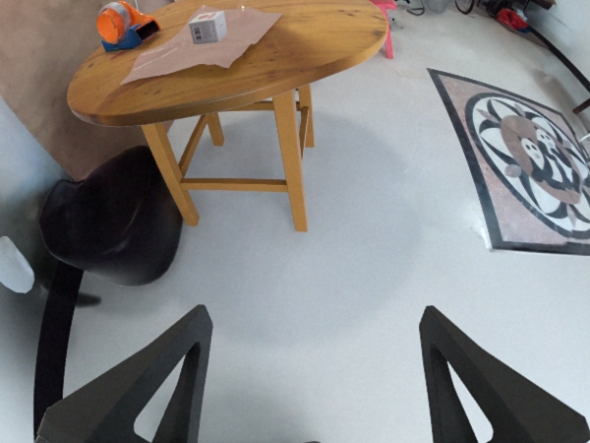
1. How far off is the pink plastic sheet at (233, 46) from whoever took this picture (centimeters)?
32.9 cm
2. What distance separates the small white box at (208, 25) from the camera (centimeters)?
33.5 cm
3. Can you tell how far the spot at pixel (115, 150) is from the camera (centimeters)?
79.5 cm
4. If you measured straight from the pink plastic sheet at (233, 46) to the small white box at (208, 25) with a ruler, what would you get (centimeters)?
7.1 cm
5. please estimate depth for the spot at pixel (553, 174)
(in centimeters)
92.7 cm
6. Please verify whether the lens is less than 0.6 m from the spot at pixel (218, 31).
yes
